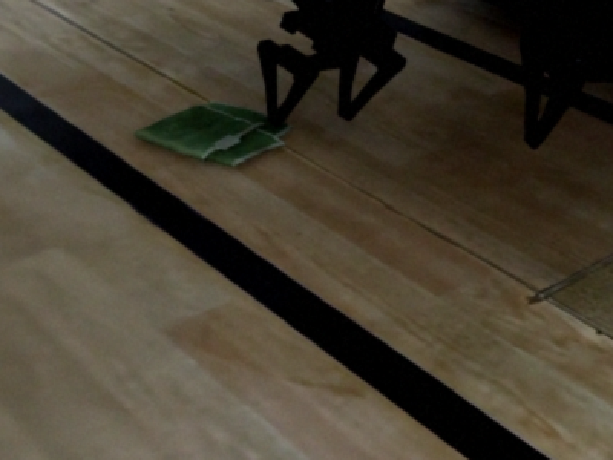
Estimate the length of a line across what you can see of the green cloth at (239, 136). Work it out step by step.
Physical size: about 12.6 cm
Edges: (156, 121), (284, 145)
Apparent size = sqrt((284 - 156)^2 + (145 - 121)^2) = 130 px
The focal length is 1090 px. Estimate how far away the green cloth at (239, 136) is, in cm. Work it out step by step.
Depth = focal length * physical size / apparent size = 1090 * 12.6 / 130 = 105.6 cm
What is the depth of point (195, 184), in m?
0.954
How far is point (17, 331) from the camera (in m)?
0.764
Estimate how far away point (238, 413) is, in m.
0.699
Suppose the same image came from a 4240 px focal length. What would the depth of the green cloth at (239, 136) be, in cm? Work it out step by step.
Depth = focal length * physical size / apparent size = 4240 * 12.6 / 130 = 411.0 cm
